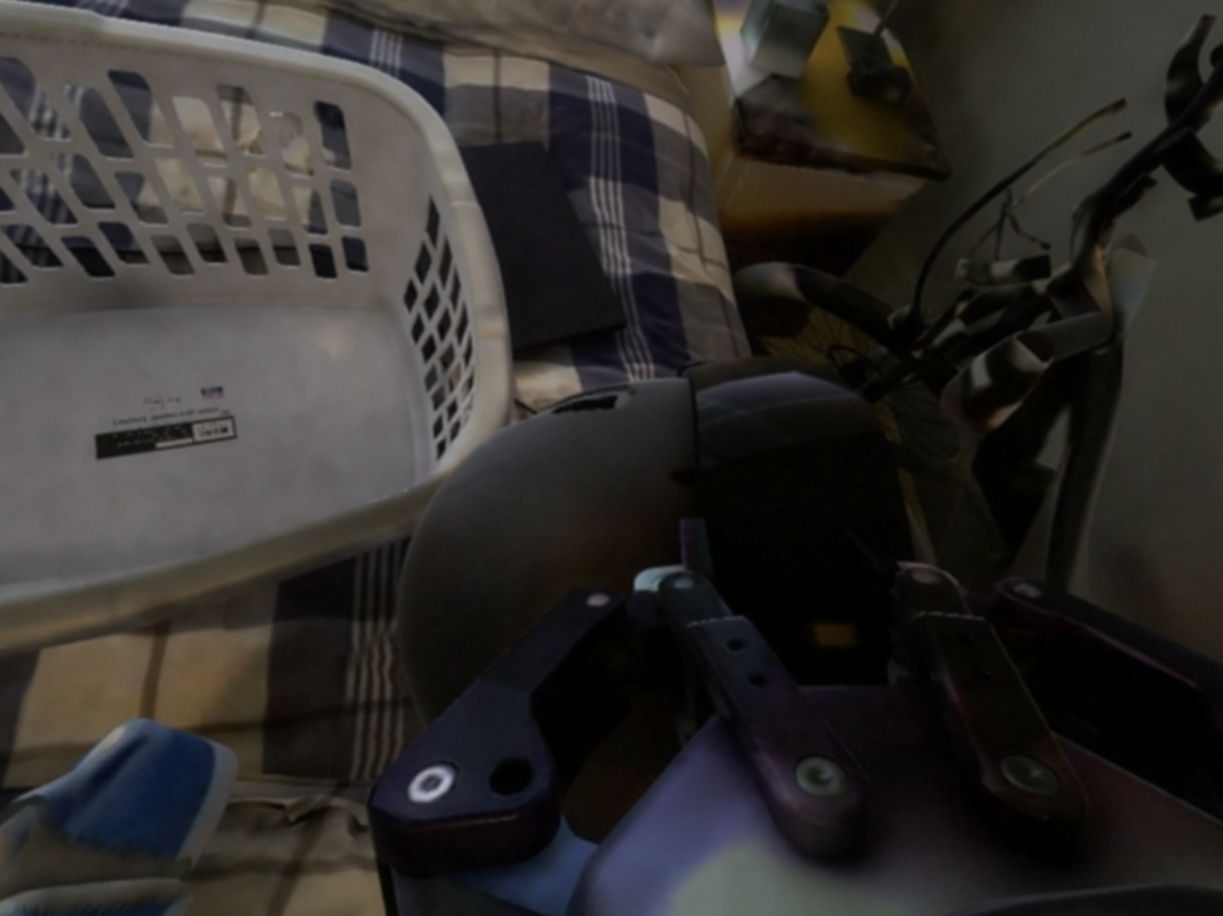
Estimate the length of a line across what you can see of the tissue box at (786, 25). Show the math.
Physical size: about 14.6 cm
Edges: (748, 10), (818, 38)
Size in pixels = sqrt((818 - 748)^2 + (38 - 10)^2) = 75 px
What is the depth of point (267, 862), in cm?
34.0
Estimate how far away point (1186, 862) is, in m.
0.062
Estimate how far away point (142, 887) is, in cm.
24.9
